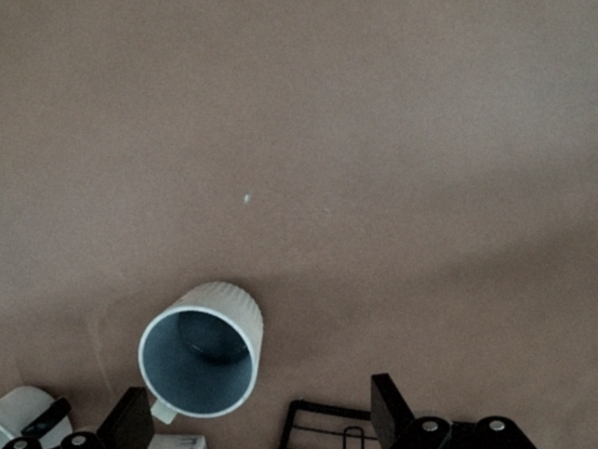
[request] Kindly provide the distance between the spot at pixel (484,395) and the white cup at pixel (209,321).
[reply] 275 mm.
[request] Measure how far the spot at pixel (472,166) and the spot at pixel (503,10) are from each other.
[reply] 167 mm.
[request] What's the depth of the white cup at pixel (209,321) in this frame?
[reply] 331 mm.
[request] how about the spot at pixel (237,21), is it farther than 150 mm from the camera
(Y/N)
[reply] Y.
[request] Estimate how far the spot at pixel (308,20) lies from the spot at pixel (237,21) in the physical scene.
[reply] 62 mm.
